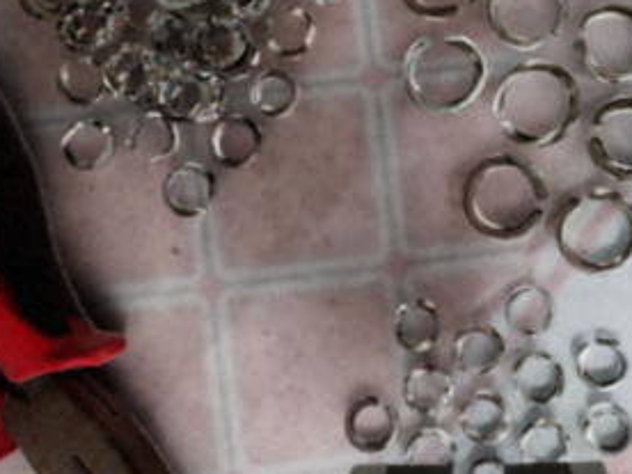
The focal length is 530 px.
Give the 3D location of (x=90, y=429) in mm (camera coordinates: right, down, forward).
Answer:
(-33, 30, 112)

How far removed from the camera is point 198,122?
10.7 centimetres

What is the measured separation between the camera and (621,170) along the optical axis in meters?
0.083

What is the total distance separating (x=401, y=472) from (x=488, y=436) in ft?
0.087

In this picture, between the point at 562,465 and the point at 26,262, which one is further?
the point at 26,262

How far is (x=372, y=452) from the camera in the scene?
0.106m

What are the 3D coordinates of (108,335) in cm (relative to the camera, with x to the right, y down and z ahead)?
(-3.3, 1.6, 11.6)

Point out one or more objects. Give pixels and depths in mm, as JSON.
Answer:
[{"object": "large jump ring", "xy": [603, 166], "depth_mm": 84}]

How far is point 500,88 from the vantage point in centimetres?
8.9

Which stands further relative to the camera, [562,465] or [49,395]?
[49,395]

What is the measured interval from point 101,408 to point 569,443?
0.082 m

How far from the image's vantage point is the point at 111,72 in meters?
0.110

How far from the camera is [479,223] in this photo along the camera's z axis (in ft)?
0.305

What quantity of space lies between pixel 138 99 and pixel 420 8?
2.22 inches

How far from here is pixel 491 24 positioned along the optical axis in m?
0.088

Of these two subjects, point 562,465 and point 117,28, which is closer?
point 562,465

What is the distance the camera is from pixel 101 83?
11.4 centimetres
